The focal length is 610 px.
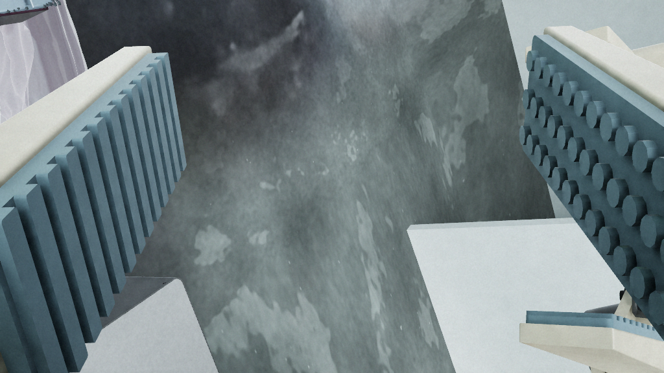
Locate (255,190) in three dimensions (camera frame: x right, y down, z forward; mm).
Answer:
(-166, 9, 1312)

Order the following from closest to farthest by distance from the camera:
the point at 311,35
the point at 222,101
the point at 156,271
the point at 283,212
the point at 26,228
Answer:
the point at 26,228 < the point at 156,271 < the point at 222,101 < the point at 283,212 < the point at 311,35

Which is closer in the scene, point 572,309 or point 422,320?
point 572,309

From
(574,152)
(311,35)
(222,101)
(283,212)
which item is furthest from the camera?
(311,35)

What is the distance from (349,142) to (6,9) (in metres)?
1.403

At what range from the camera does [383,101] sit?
177.1cm

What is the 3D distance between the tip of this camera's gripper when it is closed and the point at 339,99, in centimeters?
150.7

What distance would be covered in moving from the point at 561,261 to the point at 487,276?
0.225 meters

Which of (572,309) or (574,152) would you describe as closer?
(574,152)

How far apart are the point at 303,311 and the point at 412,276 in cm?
51.8

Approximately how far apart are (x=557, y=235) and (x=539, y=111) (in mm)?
1592

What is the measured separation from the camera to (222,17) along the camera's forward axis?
1.273 meters

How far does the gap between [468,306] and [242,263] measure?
2.820ft

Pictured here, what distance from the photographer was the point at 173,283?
2.473 feet

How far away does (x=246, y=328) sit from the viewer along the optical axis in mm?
1259

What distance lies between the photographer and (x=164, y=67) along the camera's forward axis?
91 millimetres

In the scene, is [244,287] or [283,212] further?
[283,212]

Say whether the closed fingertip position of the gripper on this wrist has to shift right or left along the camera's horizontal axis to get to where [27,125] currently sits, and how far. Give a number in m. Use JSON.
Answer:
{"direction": "left", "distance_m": 0.034}

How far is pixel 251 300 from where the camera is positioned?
50.30 inches

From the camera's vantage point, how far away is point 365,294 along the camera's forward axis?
1620 mm

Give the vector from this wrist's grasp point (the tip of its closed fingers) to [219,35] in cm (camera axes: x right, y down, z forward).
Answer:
(-23.6, -29.7, 116.2)

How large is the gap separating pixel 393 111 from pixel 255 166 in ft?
2.074

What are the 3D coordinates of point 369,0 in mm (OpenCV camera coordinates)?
(107, -534, 1750)

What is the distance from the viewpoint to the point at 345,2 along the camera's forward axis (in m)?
1.650

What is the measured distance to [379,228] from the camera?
169.9 centimetres

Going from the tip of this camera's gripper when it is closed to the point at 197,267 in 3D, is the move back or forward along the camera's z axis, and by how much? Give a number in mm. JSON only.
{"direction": "forward", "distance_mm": 1068}

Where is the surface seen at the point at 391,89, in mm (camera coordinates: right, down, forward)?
(177, -289, 1812)
